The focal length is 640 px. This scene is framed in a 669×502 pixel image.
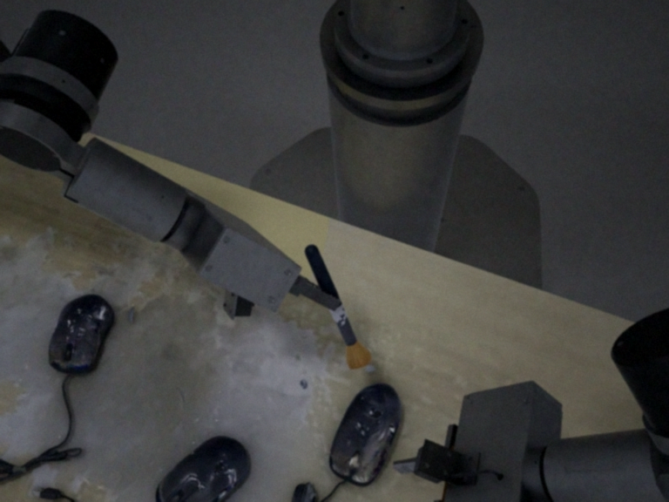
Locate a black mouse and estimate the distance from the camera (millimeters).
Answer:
[217, 458], 690 millimeters

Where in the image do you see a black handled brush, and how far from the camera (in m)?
(325, 281), 0.608 m

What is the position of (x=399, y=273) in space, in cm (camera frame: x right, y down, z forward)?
(8.2, 2.8, 80.7)

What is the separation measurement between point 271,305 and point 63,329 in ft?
1.204

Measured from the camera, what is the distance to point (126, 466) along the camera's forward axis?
721 mm

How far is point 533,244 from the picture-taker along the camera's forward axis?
120.4 centimetres

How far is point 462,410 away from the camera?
0.564 m

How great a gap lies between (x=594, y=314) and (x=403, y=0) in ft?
1.454

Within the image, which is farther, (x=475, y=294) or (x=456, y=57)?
(x=475, y=294)

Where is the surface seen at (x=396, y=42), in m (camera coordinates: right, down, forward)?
(0.058, -0.193, 0.595)

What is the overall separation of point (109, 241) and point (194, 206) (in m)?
0.373

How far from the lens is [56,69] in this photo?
1.485ft

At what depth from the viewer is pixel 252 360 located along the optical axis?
76.6cm

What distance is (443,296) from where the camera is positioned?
0.790 metres

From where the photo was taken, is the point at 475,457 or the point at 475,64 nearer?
the point at 475,457

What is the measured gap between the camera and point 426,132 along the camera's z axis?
679 mm

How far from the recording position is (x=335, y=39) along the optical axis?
0.645m

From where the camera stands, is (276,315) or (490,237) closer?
(276,315)

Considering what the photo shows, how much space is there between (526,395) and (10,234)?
0.692 meters
